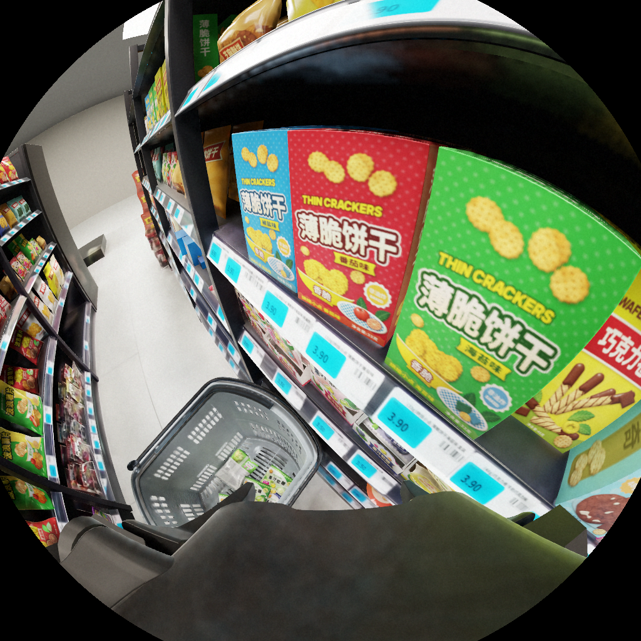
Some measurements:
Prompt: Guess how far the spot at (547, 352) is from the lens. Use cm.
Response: 7.4 cm

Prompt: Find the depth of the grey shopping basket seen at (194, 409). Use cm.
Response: 57.2 cm

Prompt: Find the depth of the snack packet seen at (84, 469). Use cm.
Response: 50.3 cm

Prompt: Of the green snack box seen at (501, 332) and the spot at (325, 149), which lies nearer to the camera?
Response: The green snack box seen at (501, 332)

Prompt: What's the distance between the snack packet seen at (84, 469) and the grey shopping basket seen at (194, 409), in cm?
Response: 66.3 cm

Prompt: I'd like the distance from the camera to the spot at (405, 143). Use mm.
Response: 92 mm

